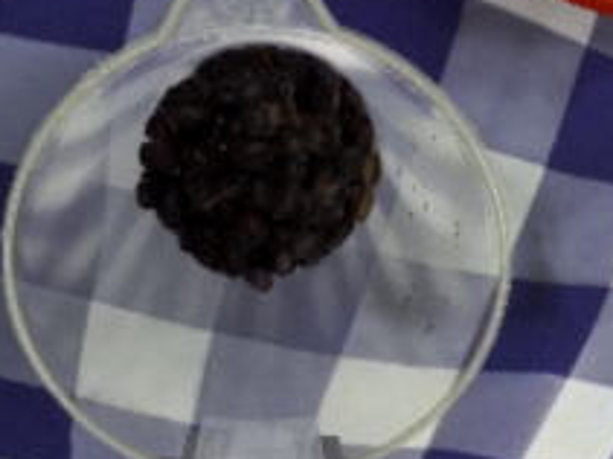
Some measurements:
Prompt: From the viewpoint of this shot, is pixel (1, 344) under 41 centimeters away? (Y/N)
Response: Y

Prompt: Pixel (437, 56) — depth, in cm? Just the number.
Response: 18

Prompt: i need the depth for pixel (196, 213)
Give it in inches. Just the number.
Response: 7

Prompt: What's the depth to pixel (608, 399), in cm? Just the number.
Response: 23

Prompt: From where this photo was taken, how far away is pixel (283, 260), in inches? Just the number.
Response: 7

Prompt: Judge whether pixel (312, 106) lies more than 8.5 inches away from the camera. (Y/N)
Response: N

